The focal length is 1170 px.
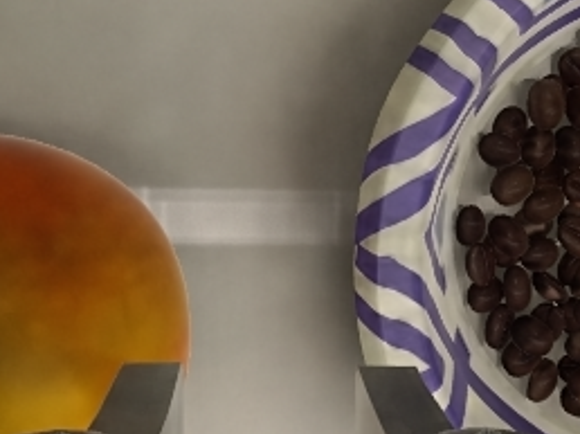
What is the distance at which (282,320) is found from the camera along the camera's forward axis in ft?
0.839

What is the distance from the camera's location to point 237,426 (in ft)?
0.843

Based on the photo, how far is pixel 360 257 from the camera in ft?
0.727

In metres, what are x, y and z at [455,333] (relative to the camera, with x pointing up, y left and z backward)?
(-0.025, -0.035, -0.253)

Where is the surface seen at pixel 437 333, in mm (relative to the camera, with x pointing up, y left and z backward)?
(-23, -29, -233)

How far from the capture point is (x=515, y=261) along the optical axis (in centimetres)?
25.9

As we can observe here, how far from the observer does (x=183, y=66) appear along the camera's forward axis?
24.4cm

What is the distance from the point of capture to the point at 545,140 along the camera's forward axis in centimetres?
25.2

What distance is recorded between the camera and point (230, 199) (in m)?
0.250

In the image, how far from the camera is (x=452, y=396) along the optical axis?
23.1 centimetres

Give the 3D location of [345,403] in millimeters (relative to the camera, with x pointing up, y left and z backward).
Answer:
(-41, -12, -261)

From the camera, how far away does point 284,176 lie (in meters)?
0.251
